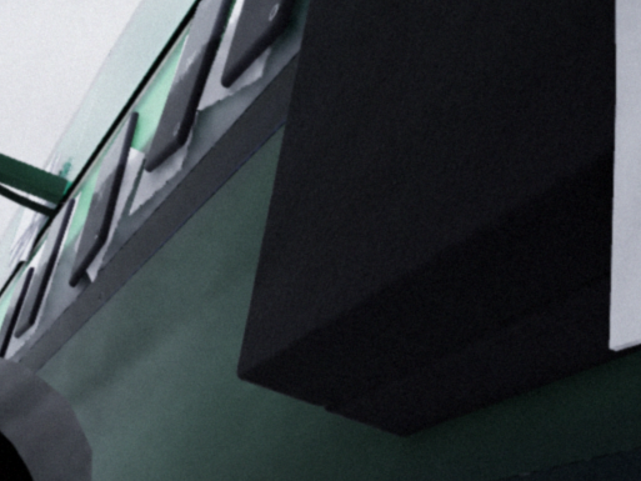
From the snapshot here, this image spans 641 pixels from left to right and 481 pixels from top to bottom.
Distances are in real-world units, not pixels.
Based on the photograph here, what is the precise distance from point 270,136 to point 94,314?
415 millimetres

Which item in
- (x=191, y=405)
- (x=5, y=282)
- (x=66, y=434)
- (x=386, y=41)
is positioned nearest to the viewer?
(x=66, y=434)

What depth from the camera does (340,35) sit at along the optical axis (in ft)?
1.236

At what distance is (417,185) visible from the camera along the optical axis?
26.9 cm

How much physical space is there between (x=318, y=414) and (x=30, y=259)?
4.542 feet

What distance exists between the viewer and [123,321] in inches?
33.72

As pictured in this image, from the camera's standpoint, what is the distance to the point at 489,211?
9.06 inches

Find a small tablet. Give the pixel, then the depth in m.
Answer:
(104, 208), 1.106 m

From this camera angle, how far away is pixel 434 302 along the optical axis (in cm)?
26.6

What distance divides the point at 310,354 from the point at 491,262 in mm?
87

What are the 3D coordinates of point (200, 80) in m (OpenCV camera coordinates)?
(-0.114, -0.152, 0.896)

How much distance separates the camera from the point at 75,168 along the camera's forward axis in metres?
1.522

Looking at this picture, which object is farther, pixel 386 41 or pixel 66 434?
pixel 386 41

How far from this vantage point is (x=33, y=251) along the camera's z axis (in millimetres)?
1723

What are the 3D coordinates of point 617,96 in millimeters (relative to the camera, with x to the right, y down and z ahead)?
(61, -29, 199)

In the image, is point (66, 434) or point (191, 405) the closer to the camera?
point (66, 434)

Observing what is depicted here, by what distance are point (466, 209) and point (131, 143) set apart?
979 millimetres

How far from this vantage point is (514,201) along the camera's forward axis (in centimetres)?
22.2
